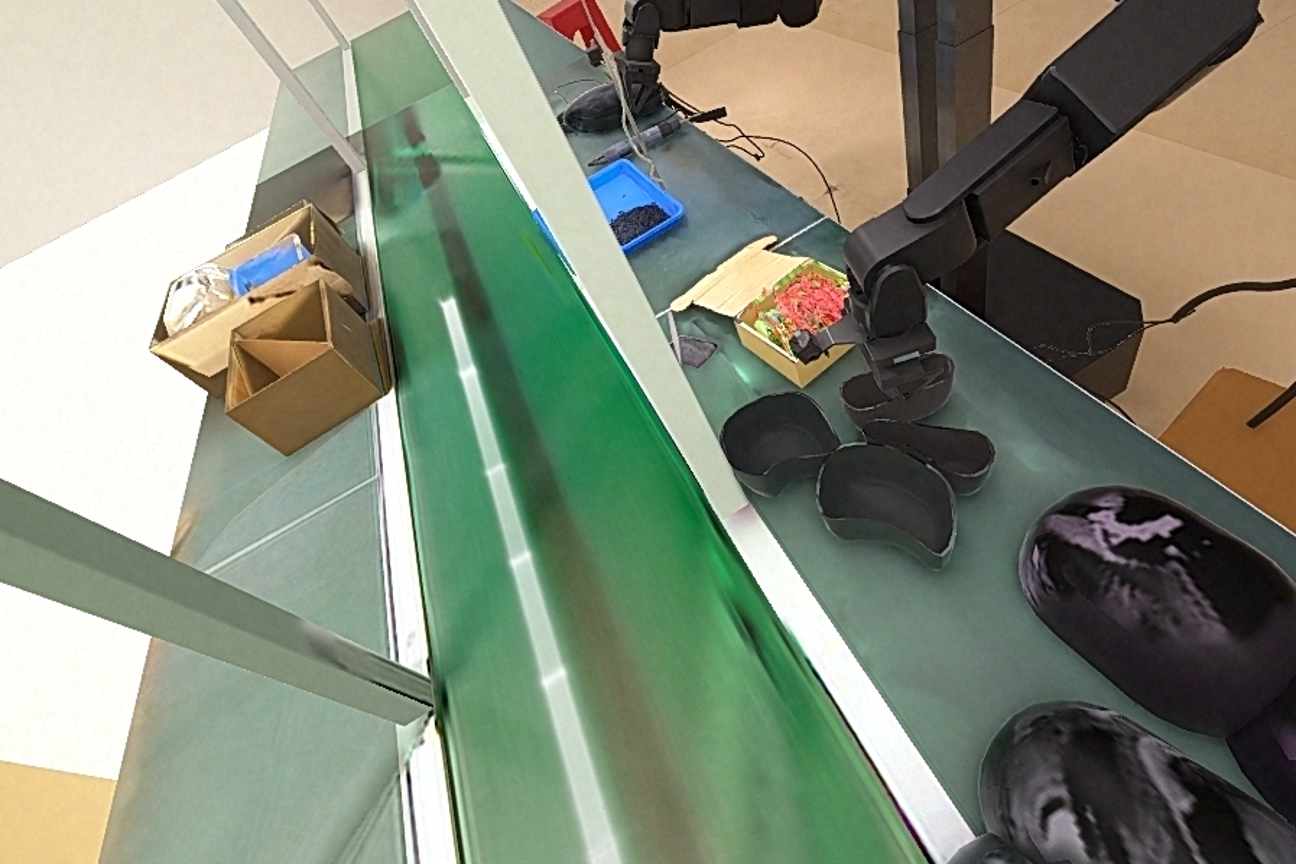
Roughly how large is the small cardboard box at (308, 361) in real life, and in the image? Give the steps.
True size ≈ 33.2 cm
Endpoints: (226, 414), (366, 326)
Size in the image = sqrt((366 - 226)^2 + (414 - 326)^2) = 165 px
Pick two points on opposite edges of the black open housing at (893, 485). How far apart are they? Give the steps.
True size ≈ 10.1 cm
Endpoints: (876, 540), (905, 451)
Size in the image = sqrt((905 - 876)^2 + (540 - 451)^2) = 94 px
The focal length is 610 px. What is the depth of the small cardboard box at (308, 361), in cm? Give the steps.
Distance from the camera = focal length * true size / size in the image = 610 * 33.2 / 165 = 122.7 cm
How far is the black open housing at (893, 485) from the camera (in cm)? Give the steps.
Distance from the camera = focal length * true size / size in the image = 610 * 10.1 / 94 = 65.5 cm
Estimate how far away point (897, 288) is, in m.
0.569
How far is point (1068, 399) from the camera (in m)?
0.713
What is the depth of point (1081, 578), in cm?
51.5
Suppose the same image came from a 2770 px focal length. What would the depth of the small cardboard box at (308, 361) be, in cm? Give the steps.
Distance from the camera = focal length * true size / size in the image = 2770 * 33.2 / 165 = 557.4 cm
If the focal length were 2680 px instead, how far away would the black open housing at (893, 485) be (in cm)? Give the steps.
Distance from the camera = focal length * true size / size in the image = 2680 * 10.1 / 94 = 288.0 cm
